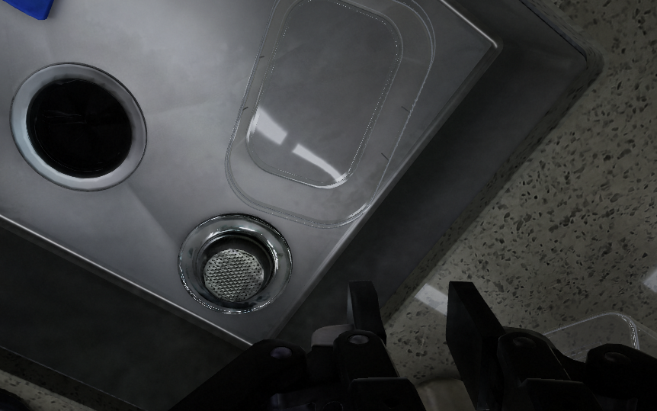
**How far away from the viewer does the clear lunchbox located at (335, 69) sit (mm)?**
It's roughly 449 millimeters from the lens.

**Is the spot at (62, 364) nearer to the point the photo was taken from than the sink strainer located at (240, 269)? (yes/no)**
Yes.

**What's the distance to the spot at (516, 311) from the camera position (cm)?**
It's roughly 38.3 centimeters from the lens.

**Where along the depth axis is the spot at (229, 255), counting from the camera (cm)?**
49.0 centimeters, roughly.

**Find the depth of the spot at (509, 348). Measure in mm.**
Maybe 122 millimeters.

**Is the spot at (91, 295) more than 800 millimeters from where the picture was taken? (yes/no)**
No.

